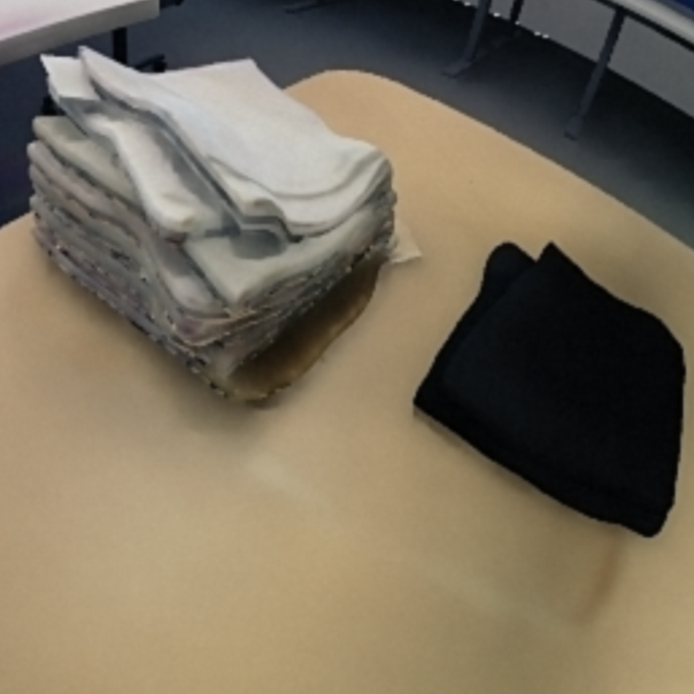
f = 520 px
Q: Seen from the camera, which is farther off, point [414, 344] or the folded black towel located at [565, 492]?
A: Point [414, 344].
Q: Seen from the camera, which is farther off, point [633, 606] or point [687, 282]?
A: Point [687, 282].
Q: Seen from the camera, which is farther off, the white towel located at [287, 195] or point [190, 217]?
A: The white towel located at [287, 195].
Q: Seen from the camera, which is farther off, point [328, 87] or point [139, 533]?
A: Point [328, 87].
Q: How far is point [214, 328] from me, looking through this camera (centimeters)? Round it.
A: ~22cm.
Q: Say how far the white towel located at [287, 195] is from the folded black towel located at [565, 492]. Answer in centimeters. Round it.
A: ~22cm.
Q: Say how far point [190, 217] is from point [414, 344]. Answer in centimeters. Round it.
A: ~17cm.
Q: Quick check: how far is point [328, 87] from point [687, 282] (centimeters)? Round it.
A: ~42cm.
